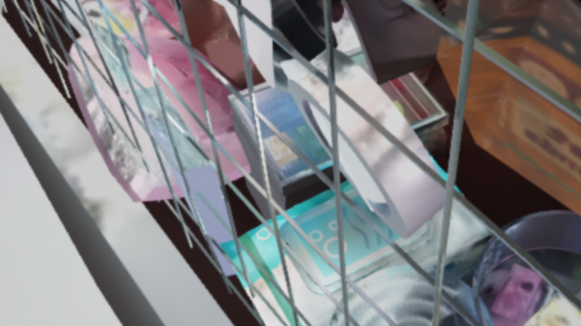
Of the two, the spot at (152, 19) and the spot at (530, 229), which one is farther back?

The spot at (152, 19)

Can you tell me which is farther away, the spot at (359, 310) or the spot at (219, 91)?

The spot at (219, 91)

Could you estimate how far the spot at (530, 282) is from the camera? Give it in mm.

491 mm

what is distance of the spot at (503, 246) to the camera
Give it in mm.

500 mm

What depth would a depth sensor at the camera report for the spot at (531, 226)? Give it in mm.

496 mm

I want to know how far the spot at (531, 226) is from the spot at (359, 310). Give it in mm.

130 mm

